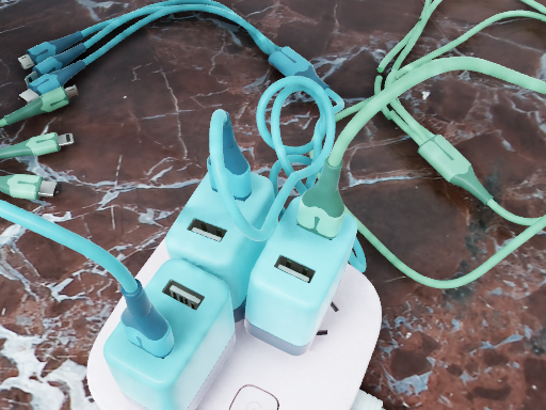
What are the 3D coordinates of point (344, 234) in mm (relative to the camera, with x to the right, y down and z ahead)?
(24, 10, 220)

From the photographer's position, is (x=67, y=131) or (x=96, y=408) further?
(x=67, y=131)

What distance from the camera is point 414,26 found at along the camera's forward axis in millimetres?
392

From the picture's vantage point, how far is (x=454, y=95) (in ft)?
1.184

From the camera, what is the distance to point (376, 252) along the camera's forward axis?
0.998 feet

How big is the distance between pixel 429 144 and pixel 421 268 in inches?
2.54

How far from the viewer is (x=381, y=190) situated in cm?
32.4

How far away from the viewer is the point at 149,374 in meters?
0.190

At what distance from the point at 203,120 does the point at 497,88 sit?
0.167 m

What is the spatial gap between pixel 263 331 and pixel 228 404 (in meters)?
0.029

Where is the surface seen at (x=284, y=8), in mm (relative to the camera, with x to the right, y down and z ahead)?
(7, -121, 398)

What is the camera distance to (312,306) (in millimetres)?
206

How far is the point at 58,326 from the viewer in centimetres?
28.0

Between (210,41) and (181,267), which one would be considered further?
(210,41)

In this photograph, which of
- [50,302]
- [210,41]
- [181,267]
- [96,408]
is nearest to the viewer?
[181,267]

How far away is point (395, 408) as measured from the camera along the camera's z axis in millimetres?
264

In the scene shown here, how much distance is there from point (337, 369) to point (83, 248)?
0.420ft
